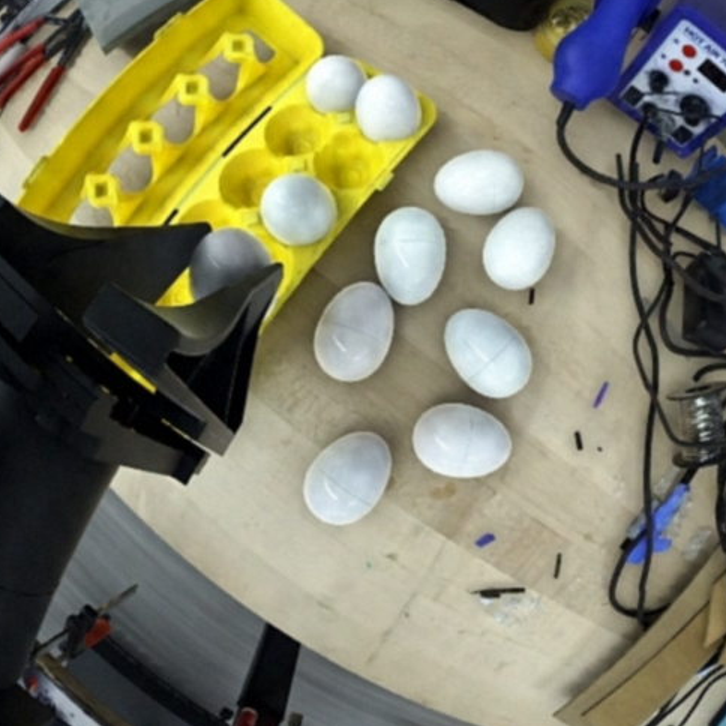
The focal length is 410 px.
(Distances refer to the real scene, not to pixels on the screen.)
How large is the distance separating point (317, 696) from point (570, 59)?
1.73 metres

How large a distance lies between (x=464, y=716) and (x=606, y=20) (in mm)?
563

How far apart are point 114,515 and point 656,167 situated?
1.61 m

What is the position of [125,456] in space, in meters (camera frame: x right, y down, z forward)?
(-0.063, 0.026, 0.096)

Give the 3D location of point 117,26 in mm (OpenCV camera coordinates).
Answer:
(-249, -313, 254)

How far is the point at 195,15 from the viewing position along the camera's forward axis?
211 mm

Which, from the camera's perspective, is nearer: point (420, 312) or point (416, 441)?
point (416, 441)

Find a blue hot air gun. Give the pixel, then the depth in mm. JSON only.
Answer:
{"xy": [588, 47], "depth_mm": 198}

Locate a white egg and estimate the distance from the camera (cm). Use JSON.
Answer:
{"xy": [461, 438], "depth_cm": 22.4}

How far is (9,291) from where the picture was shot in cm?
7.0

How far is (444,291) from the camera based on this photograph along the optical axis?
0.27 m

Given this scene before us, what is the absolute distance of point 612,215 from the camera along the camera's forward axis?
0.904 ft

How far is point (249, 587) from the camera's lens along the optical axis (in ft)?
0.87

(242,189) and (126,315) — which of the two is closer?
(126,315)

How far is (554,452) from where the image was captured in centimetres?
26.7

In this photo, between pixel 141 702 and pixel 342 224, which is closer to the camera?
pixel 342 224

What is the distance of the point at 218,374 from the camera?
14.7cm

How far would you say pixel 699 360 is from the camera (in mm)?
268

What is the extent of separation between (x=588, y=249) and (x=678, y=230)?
0.09 meters
